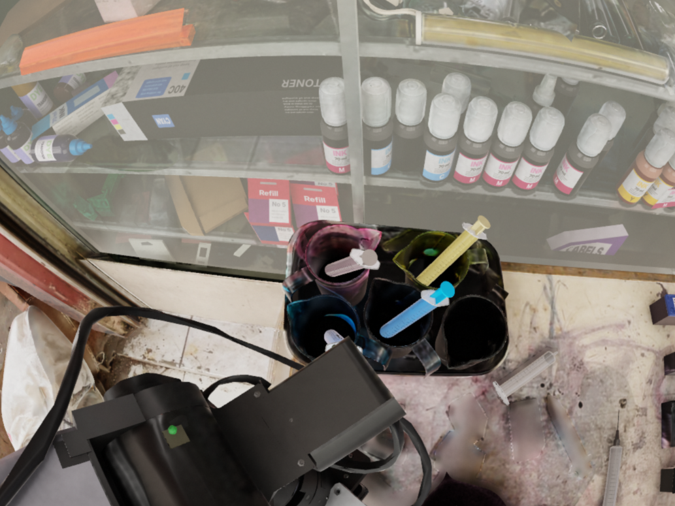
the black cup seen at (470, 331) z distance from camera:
41.4 centimetres.
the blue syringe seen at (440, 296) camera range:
35.0 centimetres.
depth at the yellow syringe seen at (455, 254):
39.5 centimetres.
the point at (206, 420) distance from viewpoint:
15.8 centimetres.
